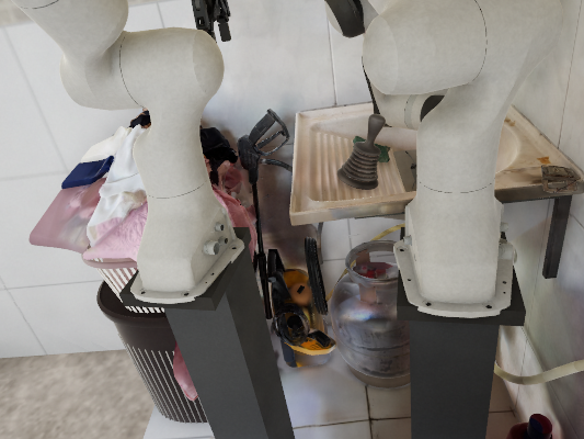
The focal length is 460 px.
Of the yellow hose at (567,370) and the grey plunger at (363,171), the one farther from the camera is the grey plunger.
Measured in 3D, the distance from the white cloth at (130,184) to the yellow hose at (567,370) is 1.05 m.
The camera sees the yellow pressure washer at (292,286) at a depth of 1.63 m.
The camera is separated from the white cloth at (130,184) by 1.21 m.
